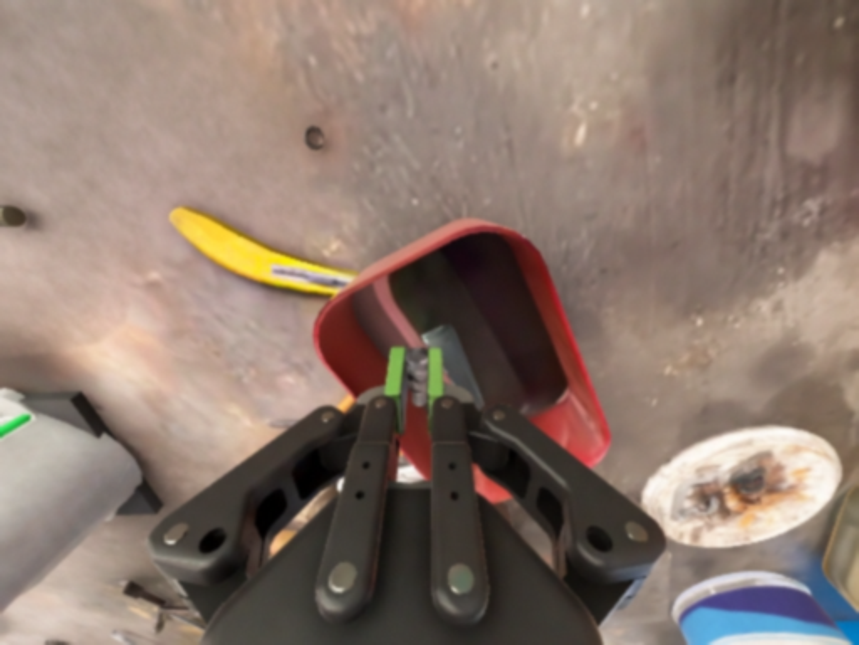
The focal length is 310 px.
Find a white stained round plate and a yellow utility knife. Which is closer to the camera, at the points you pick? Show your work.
White stained round plate: pixel (742, 503), depth ≈ 32.7 cm
Yellow utility knife: pixel (274, 262), depth ≈ 21.7 cm
Depths: 21.7 < 32.7
Closer to the camera: yellow utility knife
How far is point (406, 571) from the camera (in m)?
0.072
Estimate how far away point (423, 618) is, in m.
0.065
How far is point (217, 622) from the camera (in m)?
0.065
